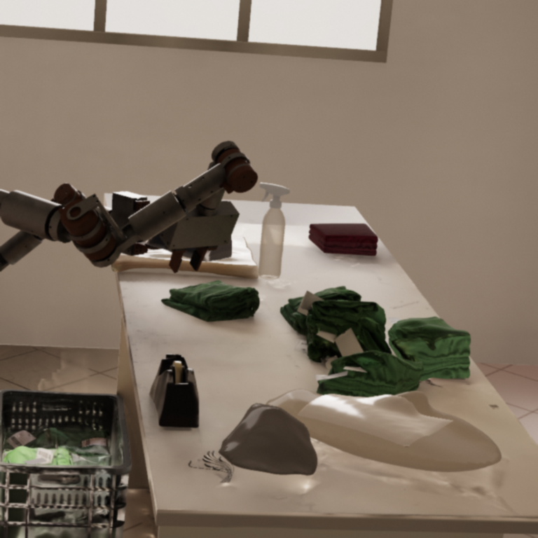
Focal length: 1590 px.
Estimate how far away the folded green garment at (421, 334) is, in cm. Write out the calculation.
True span ~ 16.0 cm
Endpoints: (395, 335), (469, 333)
Apparent span = sqrt((469 - 395)**2 + (335 - 333)**2) = 74 px
Depth = focal length * true span / apparent span = 1590 * 16.0 / 74 = 343.8 cm
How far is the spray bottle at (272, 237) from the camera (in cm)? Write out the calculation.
True span ~ 18.3 cm
Endpoints: (268, 279), (275, 208)
Apparent span = sqrt((275 - 268)**2 + (279 - 208)**2) = 71 px
Depth = focal length * true span / apparent span = 1590 * 18.3 / 71 = 409.8 cm
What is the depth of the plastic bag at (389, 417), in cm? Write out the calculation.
True span ~ 23.7 cm
Endpoints: (319, 397), (436, 431)
Apparent span = sqrt((436 - 319)**2 + (431 - 397)**2) = 122 px
Depth = focal length * true span / apparent span = 1590 * 23.7 / 122 = 308.9 cm
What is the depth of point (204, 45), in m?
5.549
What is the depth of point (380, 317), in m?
3.474
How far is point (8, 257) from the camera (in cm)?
403.8
